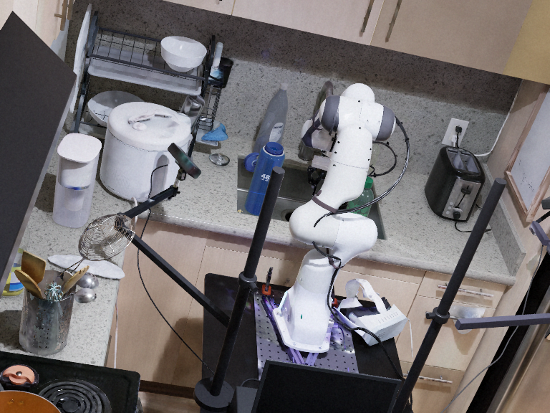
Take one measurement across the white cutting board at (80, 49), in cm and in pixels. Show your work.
Actual size ~ 33.8 cm
Edge pixels: (72, 113), (85, 11)
Size in pixels = sqrt((85 - 72)**2 + (113 - 11)**2) = 103 px
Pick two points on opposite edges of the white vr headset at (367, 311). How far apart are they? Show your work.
Actual size ~ 20.8 cm
Edge pixels: (346, 292), (394, 336)
Size in pixels = sqrt((394 - 346)**2 + (336 - 292)**2) = 65 px
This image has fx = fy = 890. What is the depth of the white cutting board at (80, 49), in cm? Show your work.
Depth = focal length * actual size / size in pixels = 890 * 33.8 / 103 = 292.1 cm
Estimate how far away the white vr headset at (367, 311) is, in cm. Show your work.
Depth = focal length * actual size / size in pixels = 890 * 20.8 / 65 = 284.8 cm
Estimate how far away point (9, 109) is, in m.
1.45
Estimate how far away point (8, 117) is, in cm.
142.9
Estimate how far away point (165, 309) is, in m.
3.09
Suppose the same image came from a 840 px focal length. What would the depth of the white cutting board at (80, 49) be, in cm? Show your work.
Depth = focal length * actual size / size in pixels = 840 * 33.8 / 103 = 275.7 cm
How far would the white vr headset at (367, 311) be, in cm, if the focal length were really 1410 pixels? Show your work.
Depth = focal length * actual size / size in pixels = 1410 * 20.8 / 65 = 451.2 cm
